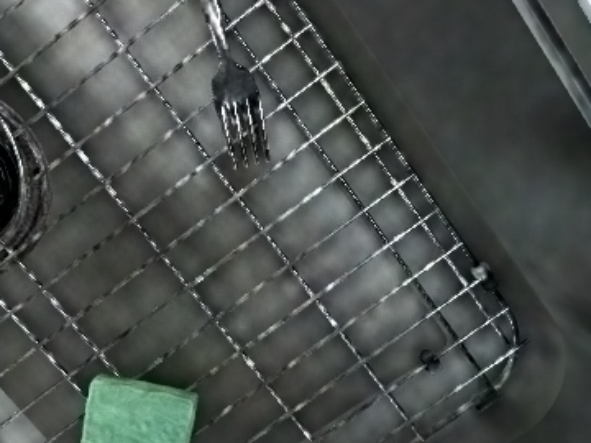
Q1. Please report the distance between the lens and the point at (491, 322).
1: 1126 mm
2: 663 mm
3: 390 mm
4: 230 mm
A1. 3

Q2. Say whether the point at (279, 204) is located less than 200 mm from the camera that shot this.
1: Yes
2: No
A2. 2

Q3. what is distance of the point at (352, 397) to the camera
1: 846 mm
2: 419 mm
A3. 2

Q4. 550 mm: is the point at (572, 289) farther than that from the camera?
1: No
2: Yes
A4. 1

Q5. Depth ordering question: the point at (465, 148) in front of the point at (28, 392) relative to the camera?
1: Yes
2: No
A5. 1

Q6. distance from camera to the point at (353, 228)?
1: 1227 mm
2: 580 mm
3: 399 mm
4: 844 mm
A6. 3

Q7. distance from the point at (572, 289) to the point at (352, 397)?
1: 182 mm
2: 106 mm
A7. 1

